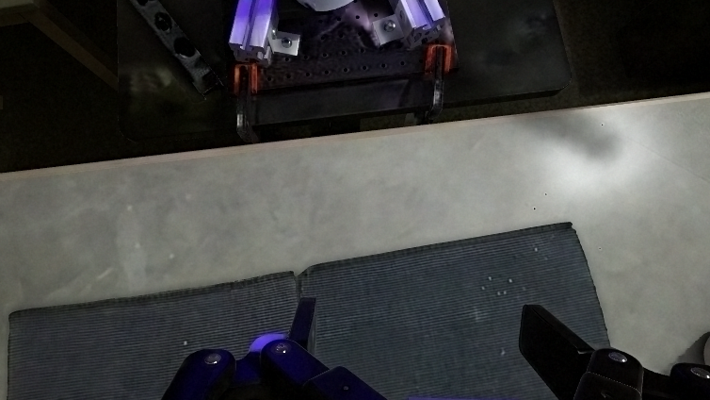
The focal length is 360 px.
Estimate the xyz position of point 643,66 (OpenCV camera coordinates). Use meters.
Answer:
(0.946, -0.434, 1.237)

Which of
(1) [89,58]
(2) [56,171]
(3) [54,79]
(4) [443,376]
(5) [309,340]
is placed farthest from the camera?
(3) [54,79]

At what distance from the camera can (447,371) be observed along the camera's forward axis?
0.40 m

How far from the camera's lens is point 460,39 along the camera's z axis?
1.670 ft

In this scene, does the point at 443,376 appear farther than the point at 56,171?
No

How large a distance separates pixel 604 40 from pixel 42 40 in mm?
2015

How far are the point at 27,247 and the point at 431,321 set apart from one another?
480 millimetres

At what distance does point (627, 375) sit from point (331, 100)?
440 mm

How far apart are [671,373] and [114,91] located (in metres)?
1.55

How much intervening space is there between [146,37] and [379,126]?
0.85 meters

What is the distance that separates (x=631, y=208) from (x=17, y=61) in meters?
1.82

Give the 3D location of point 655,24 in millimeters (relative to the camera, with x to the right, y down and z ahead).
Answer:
(935, -544, 1178)

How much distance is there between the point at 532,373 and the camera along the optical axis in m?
0.40

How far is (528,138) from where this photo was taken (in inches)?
18.09

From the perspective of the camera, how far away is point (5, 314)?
0.40 m

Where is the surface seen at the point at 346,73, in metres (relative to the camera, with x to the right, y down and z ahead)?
(-0.011, -0.164, 0.481)

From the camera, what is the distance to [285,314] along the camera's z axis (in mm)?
407

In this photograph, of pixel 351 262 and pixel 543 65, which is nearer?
pixel 351 262

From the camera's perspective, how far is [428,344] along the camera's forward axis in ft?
1.33

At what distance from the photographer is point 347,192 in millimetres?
440

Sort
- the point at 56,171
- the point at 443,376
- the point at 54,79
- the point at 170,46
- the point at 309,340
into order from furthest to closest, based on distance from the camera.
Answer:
the point at 54,79
the point at 170,46
the point at 56,171
the point at 443,376
the point at 309,340

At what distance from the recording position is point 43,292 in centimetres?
40.8

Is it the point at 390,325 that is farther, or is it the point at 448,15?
the point at 448,15
